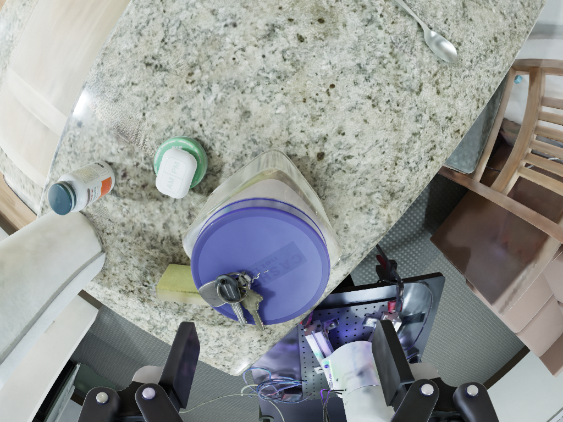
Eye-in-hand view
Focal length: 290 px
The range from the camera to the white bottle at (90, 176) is 30.6 centimeters.
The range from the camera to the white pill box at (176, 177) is 33.0 centimeters.
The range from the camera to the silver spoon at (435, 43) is 30.6 centimeters.
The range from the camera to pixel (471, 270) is 103.9 centimeters.
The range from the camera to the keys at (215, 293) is 22.6 centimeters.
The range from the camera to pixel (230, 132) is 35.1 centimeters.
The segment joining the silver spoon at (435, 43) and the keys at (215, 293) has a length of 40.6 centimeters.
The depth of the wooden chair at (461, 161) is 71.2 centimeters.
